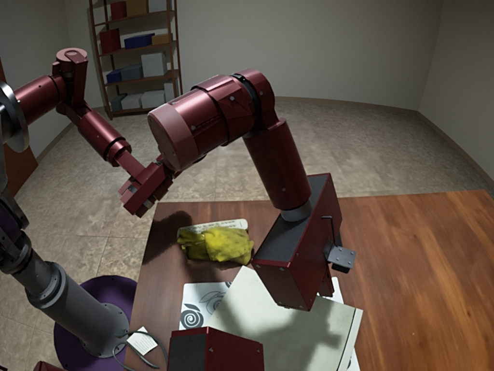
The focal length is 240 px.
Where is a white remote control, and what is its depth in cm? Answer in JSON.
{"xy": [200, 228], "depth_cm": 57.2}
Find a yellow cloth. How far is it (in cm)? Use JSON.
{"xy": [200, 249], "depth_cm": 51.9}
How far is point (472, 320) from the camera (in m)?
0.35
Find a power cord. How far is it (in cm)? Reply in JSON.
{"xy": [142, 340], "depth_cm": 36.9}
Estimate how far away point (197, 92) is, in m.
0.18
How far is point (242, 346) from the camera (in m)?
0.18
